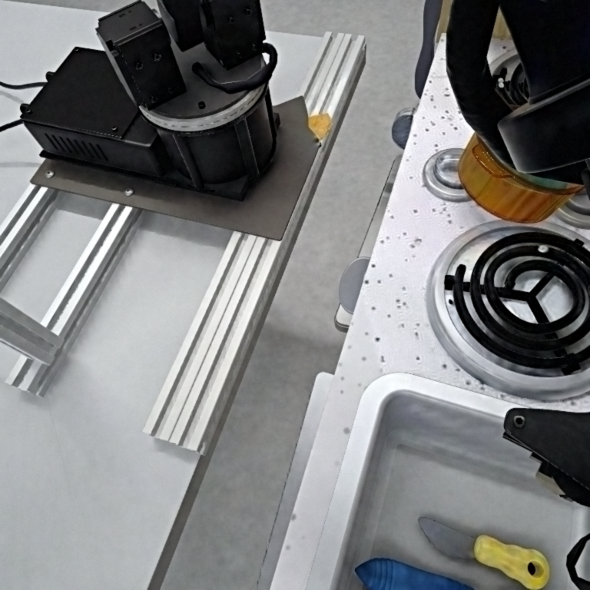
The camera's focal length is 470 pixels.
Prompt: At what distance from the camera does point (289,150) appear?
Response: Approximately 38.8 cm.

Prompt: the amber see-through pot seen at (512,197) further than 42 cm from cam
Response: No.

Prompt: distance camera the knife seen at (439,538)
Response: Approximately 32.2 cm.

Prompt: How far does the camera sit from point (408,86)?
Response: Approximately 128.8 cm.

